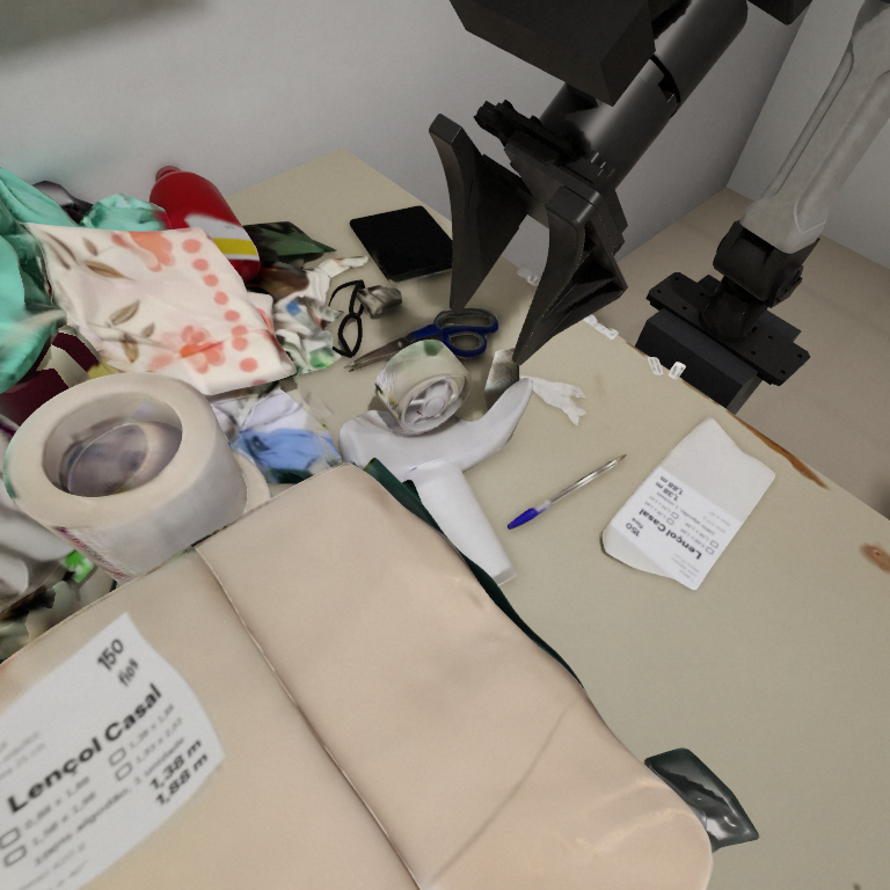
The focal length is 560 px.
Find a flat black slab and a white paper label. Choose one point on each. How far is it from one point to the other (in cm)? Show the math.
Flat black slab: at (395, 246), depth ≈ 75.1 cm
White paper label: at (722, 486), depth ≈ 57.2 cm
Gap across the image ≈ 46.7 cm
Depth gap = 75.1 - 57.2 = 17.9 cm
Total distance = √(gap across the image² + depth gap²) = √(46.7² + 17.9²) = 50.0 cm
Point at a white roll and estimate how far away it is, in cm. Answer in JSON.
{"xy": [153, 523], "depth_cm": 33.9}
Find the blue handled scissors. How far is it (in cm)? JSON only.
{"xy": [372, 356], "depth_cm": 64.3}
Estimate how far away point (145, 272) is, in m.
0.541
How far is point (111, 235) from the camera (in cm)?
53.0
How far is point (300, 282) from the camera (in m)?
0.658
